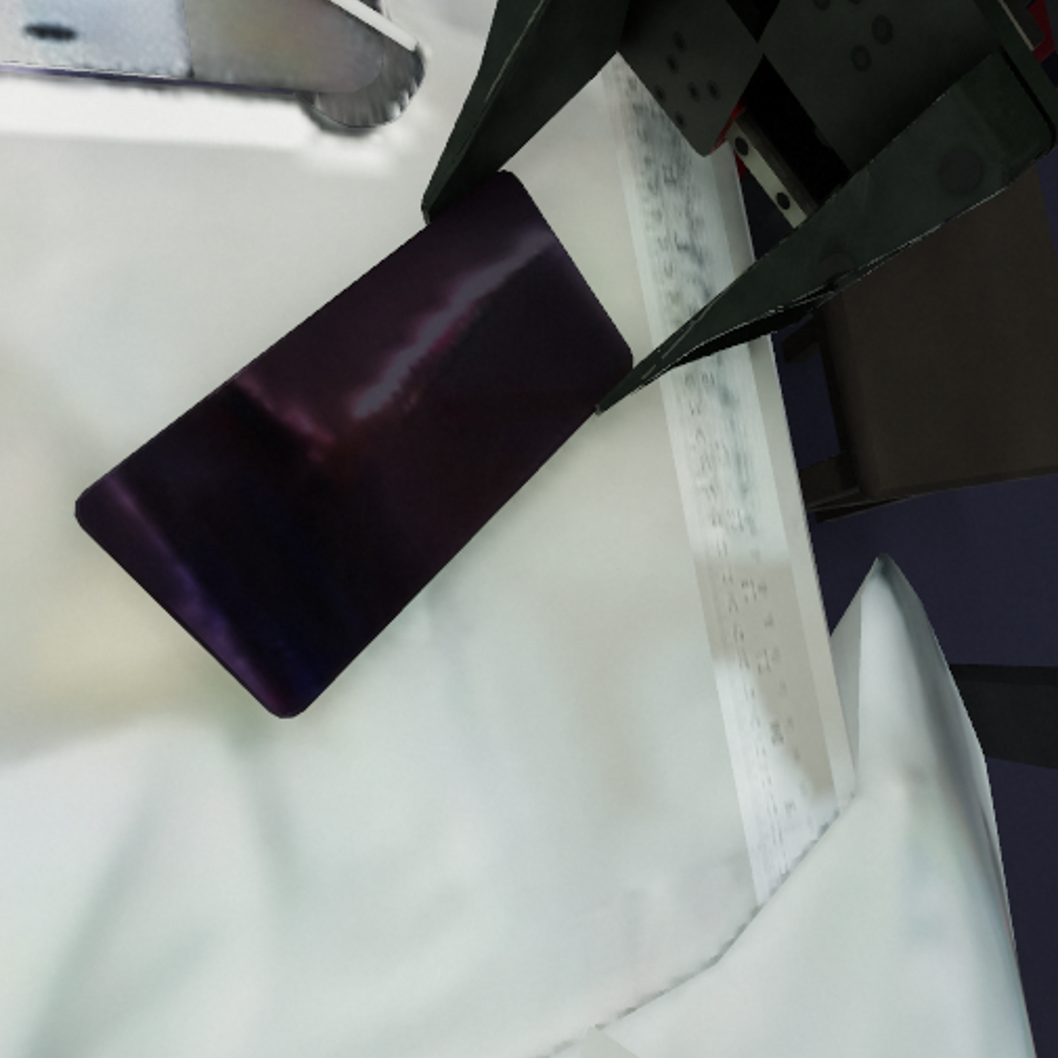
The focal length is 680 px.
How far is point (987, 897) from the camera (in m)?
0.254
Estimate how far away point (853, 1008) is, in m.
0.199
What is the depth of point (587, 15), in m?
0.172
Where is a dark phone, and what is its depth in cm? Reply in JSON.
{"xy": [382, 478], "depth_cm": 18.0}
